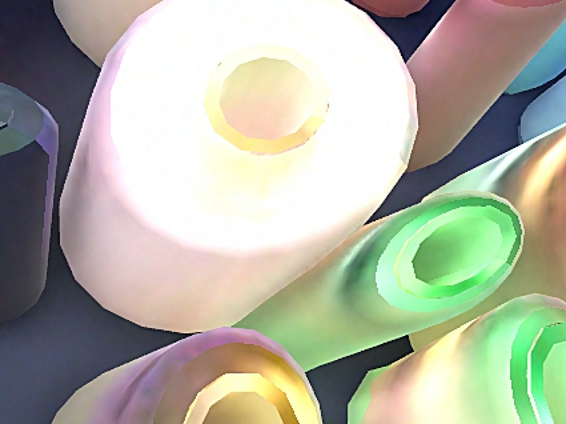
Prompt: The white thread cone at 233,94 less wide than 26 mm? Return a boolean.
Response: false

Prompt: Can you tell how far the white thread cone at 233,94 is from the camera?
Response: 221 mm

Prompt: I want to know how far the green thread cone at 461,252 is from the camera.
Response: 221 mm

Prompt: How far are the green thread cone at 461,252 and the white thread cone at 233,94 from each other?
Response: 57 mm

